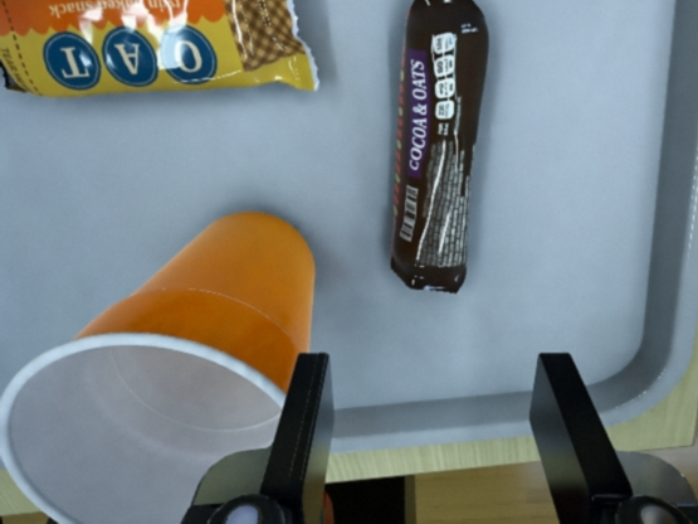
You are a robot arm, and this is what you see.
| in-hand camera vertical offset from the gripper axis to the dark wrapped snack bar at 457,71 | Up by 0.056 m. |
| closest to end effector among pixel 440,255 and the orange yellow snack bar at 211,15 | Pixel 440,255. |
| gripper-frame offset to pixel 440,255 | Right by 0.010 m, down by 0.024 m, forward by 0.104 m. |
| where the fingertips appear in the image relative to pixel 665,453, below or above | Above. |
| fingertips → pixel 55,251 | 0.224 m. |
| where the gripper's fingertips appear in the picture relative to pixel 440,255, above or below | Below. |
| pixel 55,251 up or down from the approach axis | Down. |
